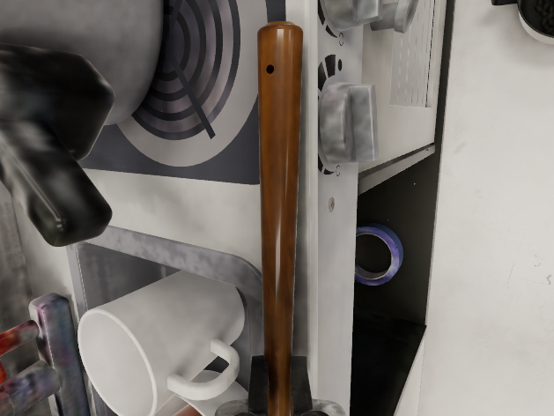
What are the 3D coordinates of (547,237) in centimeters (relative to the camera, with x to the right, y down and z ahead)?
(41.2, 4.5, 53.9)

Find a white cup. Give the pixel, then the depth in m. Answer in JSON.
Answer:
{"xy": [118, 352], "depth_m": 0.239}

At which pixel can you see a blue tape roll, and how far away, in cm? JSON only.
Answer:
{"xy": [367, 229], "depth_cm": 57.6}

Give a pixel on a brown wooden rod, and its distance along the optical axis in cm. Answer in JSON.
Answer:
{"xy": [271, 69], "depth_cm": 12.6}

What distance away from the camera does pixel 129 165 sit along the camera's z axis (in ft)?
0.676

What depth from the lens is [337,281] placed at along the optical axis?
0.750 ft

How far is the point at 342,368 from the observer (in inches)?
10.12

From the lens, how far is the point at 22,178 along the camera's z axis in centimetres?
10.2

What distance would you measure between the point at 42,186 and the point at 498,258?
0.650m

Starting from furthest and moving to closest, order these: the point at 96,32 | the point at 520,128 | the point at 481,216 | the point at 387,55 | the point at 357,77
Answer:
the point at 481,216 → the point at 520,128 → the point at 387,55 → the point at 357,77 → the point at 96,32

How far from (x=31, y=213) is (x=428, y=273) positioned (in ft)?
1.871

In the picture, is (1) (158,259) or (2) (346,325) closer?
(1) (158,259)

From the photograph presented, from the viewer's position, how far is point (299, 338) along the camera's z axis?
0.550 feet

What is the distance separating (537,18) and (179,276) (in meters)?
0.579

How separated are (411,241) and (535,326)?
0.802ft

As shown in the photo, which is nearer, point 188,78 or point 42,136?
point 42,136

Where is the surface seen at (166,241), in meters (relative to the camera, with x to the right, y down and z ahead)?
(-0.063, 0.019, 0.200)

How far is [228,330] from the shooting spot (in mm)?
239

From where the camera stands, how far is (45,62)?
0.113 metres

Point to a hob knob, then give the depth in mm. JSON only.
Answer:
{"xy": [340, 139], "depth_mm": 175}

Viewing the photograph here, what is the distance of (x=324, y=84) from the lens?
179 mm
